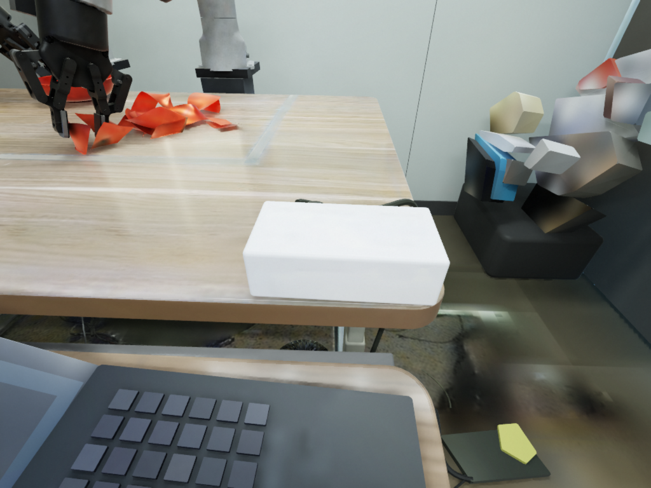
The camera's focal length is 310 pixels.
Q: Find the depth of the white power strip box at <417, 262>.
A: 0.204 m
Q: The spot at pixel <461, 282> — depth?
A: 1.514 m
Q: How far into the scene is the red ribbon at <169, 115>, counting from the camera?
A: 0.514 m
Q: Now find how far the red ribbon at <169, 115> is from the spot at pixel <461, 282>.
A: 1.416 m
